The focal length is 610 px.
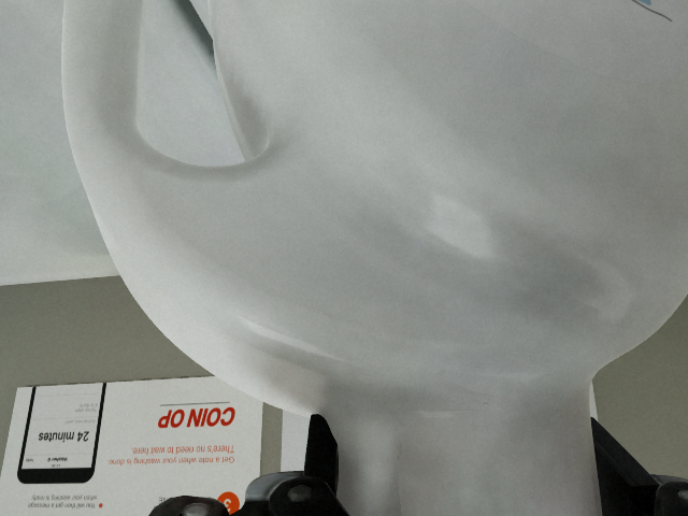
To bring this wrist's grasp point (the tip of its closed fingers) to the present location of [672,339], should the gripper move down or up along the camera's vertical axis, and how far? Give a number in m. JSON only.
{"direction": "down", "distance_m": 0.051}

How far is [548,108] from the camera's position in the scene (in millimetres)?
128

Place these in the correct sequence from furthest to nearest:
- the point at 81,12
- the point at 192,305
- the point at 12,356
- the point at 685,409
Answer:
the point at 12,356 > the point at 685,409 > the point at 81,12 > the point at 192,305

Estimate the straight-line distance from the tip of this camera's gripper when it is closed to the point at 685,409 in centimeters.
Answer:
69.4

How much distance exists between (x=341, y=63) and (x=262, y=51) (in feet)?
0.08

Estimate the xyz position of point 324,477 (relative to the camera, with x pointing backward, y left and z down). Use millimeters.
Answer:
(-124, 4, 45)

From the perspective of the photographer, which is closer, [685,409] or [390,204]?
[390,204]

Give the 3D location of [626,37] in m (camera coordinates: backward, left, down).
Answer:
(-0.141, -0.065, -0.051)

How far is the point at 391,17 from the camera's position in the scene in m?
0.13

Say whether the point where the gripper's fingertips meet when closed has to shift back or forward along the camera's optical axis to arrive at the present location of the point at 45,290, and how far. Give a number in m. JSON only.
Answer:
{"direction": "forward", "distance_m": 0.866}

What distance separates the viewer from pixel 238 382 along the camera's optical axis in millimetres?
159

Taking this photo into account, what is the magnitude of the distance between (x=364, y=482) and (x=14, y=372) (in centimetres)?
102.9

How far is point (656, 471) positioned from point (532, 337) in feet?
2.36

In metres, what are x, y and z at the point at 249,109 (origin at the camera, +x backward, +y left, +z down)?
(-0.164, 0.025, -0.040)

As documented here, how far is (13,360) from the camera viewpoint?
1.00m

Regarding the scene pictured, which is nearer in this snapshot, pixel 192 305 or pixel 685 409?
pixel 192 305

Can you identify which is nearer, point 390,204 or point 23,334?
point 390,204

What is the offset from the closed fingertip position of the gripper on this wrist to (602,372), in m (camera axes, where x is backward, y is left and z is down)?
(-0.604, -0.296, 0.094)

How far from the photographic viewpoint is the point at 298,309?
116 millimetres

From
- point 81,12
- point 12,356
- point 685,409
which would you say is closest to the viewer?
point 81,12

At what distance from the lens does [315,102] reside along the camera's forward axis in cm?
13.2

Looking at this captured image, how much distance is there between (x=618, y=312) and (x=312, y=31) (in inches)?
3.40

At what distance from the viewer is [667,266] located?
12.8 cm

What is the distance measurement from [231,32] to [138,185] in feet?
0.18

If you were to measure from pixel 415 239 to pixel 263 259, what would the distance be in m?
0.03

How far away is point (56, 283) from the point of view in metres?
1.03

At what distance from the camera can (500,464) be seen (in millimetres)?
118
